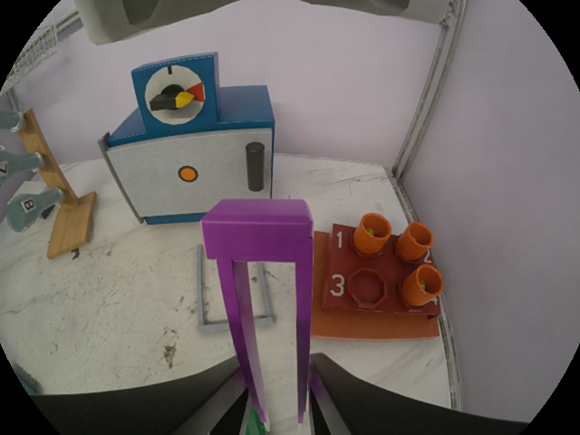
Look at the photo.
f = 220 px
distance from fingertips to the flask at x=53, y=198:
422 millimeters
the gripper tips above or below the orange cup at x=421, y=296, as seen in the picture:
below
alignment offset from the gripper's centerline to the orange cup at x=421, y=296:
right by 132 millimeters; down by 14 millimeters
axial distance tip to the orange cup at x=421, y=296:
104 millimeters
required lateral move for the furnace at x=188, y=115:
left
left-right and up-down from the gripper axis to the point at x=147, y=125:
left by 144 millimeters; up by 158 millimeters
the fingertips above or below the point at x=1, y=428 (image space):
above
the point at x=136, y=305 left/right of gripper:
left
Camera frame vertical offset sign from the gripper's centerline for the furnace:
up
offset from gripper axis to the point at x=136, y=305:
left by 191 millimeters; down by 49 millimeters
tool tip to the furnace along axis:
109 millimeters
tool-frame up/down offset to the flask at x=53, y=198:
up by 95 millimeters
